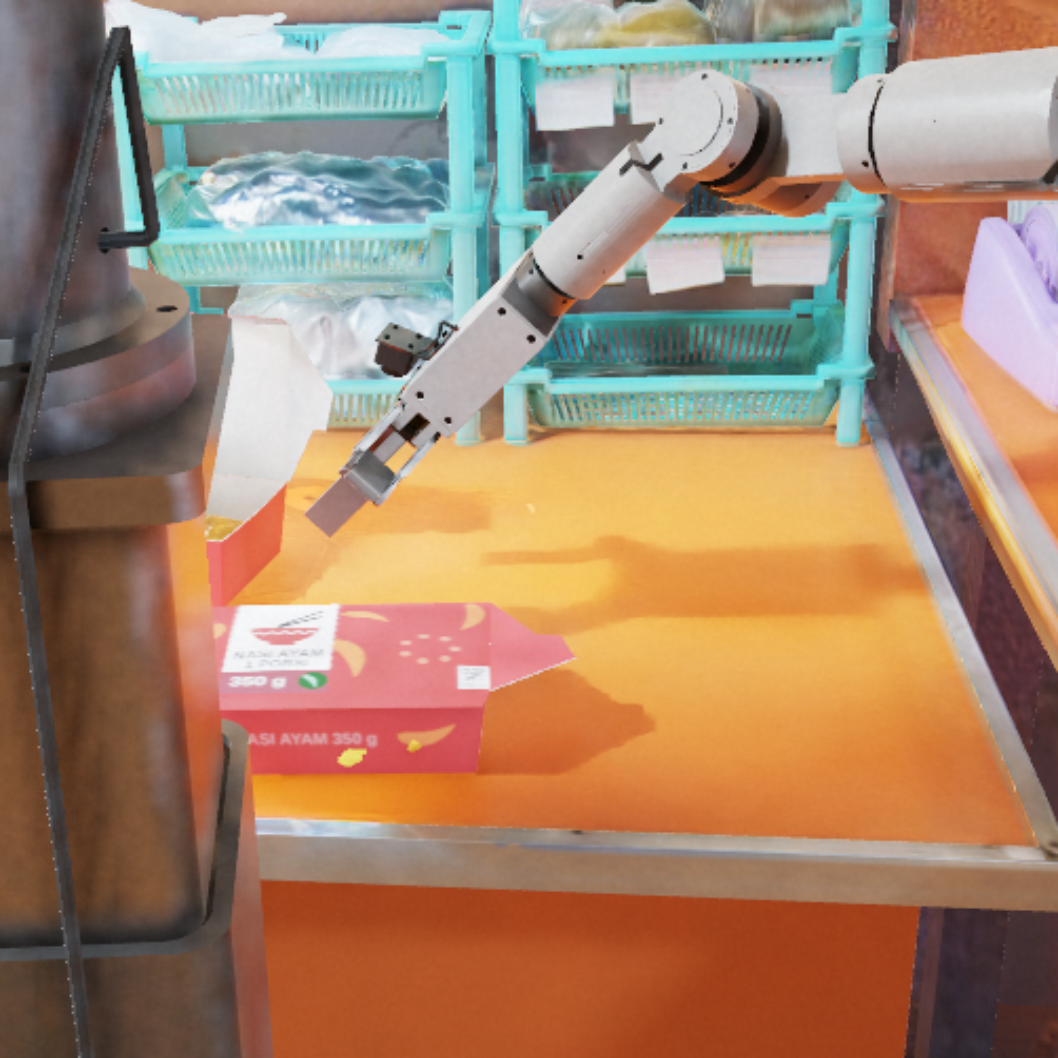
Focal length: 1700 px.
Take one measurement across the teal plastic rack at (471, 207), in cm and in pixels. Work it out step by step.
Physical size ≈ 30.3 cm
Edge pixels: (164, 160), (494, 168)
Size in pixels = √((494 − 164)² + (168 − 160)²) = 330 px
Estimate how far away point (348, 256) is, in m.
1.407
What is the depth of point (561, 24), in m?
1.352
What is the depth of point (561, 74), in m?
1.328
